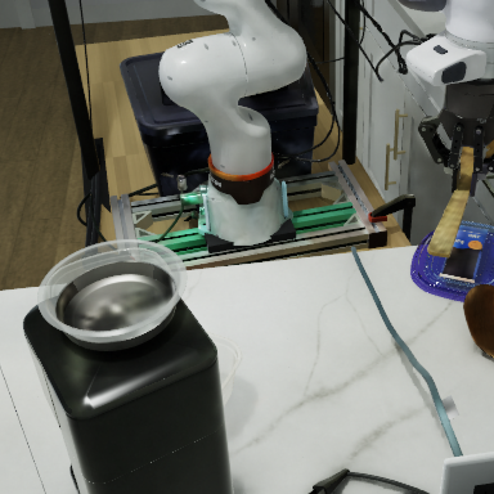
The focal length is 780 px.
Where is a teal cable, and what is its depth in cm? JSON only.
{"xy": [445, 407], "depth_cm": 69.1}
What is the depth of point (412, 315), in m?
1.09
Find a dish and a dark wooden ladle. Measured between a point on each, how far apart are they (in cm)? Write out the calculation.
Dish: at (98, 286), depth: about 74.2 cm
Dark wooden ladle: at (488, 315), depth: about 105.2 cm
Offset in the image plane: about 43.6 cm
Depth offset = 105.2 - 74.2 = 31.0 cm
Straight-line distance = sqrt(offset in the image plane^2 + depth offset^2) = sqrt(43.6^2 + 31.0^2) = 53.5 cm
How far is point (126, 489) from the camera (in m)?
0.69
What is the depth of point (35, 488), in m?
0.87
